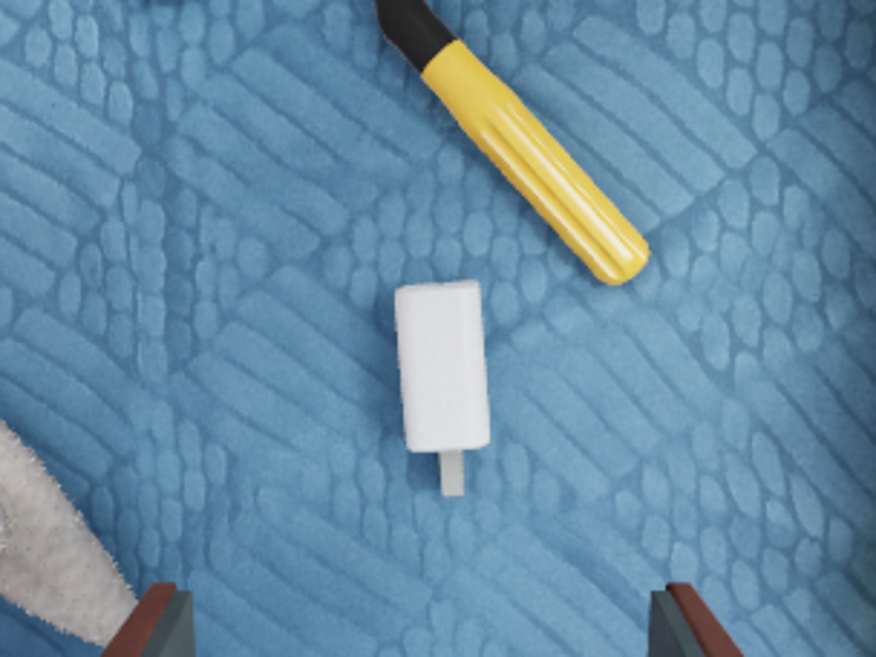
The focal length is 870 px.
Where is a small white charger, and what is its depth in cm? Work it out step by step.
Pixel: (433, 318)
Endpoints: (436, 282), (452, 495)
Apparent size = √((452 − 436)² + (495 − 282)²) = 214 px
Real size ≈ 6.4 cm
Distance = focal length × real size ÷ apparent size = 870 × 6.4 ÷ 214 = 26.0 cm
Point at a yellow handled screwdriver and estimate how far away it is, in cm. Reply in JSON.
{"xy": [485, 96], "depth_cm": 25.5}
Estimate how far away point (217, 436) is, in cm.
28.2
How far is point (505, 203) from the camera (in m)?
0.27
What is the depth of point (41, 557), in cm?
26.4
